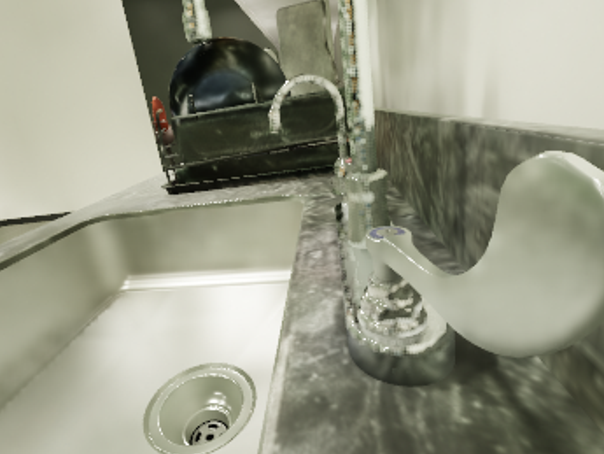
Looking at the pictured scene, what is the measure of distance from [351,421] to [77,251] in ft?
1.803

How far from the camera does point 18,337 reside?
39.5 cm

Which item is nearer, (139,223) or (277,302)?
(277,302)

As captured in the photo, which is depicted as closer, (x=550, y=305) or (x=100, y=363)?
(x=550, y=305)

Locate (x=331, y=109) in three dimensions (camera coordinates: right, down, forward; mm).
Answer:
(37, -201, 601)

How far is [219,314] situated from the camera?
0.490m

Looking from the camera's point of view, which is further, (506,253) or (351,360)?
(351,360)

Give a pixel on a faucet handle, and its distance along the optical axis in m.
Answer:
(575, 253), 0.068 m

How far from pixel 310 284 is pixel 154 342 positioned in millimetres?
302

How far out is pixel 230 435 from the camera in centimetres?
31.2

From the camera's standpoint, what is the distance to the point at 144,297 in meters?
0.553

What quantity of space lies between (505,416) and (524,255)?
10.2 centimetres

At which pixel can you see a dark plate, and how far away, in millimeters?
(216, 62), 563 millimeters

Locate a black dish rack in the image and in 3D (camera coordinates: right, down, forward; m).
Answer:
[242,128], at (-0.123, -0.179, 0.613)

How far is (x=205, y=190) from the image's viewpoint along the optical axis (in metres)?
0.638

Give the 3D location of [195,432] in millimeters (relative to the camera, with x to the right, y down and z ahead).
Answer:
(-127, 232, 366)

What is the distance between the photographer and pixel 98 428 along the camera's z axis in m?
0.315

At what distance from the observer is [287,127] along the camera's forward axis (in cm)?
61.0

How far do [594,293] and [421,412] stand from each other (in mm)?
108

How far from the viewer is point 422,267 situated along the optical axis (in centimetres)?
13.2
